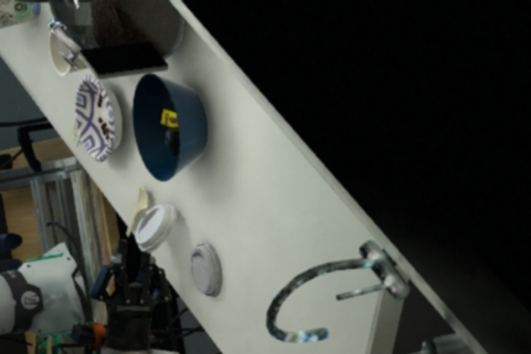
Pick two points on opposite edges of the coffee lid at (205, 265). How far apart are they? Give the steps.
True size ≈ 8.9 cm
Edge pixels: (201, 241), (210, 295)
Apparent size = √((210 − 201)² + (295 − 241)²) = 55 px
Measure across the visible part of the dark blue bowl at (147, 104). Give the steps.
True size ≈ 15.4 cm
Edge pixels: (164, 77), (176, 173)
Apparent size = √((176 − 164)² + (173 − 77)²) = 97 px
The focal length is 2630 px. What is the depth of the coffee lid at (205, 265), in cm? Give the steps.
Depth = focal length × true size / apparent size = 2630 × 8.9 / 55 = 425.6 cm
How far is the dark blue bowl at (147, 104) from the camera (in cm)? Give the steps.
Depth = focal length × true size / apparent size = 2630 × 15.4 / 97 = 417.5 cm
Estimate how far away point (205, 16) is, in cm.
397.7
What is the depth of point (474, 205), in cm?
365.7
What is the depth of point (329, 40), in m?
3.98
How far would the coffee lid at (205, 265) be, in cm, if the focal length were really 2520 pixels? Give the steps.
Depth = focal length × true size / apparent size = 2520 × 8.9 / 55 = 407.8 cm
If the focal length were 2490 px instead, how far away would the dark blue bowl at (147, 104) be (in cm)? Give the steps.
Depth = focal length × true size / apparent size = 2490 × 15.4 / 97 = 395.3 cm
